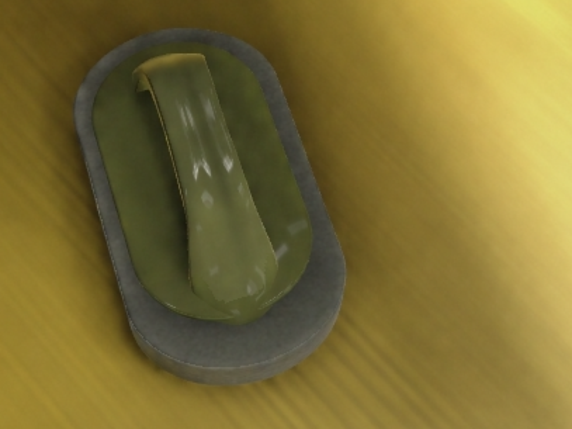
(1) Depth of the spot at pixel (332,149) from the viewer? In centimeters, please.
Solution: The camera is 41.6 cm from the spot at pixel (332,149).
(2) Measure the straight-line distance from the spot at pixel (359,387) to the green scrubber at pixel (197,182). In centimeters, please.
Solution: Around 9.4 cm.
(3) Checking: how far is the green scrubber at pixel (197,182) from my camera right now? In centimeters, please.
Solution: Roughly 34.6 cm from the viewpoint.
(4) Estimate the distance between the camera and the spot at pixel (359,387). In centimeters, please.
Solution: 37.4 cm or so.
